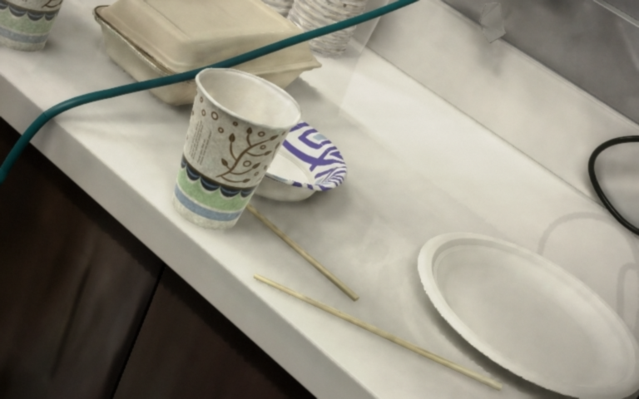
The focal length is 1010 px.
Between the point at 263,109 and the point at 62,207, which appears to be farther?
the point at 62,207

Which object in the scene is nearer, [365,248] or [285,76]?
[365,248]

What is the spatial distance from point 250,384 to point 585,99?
1.996 feet

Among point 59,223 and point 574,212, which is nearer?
point 59,223

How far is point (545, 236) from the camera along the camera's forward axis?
1.111 m

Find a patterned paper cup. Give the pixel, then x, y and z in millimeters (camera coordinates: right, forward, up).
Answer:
(231, 150), at (-70, 805, 39)

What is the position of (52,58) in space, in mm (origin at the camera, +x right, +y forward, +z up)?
(-265, 1005, 140)

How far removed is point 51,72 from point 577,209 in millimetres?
630

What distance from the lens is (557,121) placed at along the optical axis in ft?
4.137

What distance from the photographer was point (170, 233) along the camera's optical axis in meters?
0.847

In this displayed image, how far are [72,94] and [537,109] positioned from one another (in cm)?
59.7

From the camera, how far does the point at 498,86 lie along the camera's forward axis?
1299 millimetres

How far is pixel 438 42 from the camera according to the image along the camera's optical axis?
133.8 centimetres

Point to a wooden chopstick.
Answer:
[371,328]

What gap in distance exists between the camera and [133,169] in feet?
2.917

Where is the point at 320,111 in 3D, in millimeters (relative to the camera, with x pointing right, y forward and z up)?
(1, 1155, 100)

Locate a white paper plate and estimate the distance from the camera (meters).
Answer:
(492, 313), 0.919 meters

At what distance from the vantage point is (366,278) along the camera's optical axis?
89.0 centimetres

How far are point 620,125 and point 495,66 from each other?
0.583ft

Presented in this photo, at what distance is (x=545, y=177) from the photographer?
4.127 feet
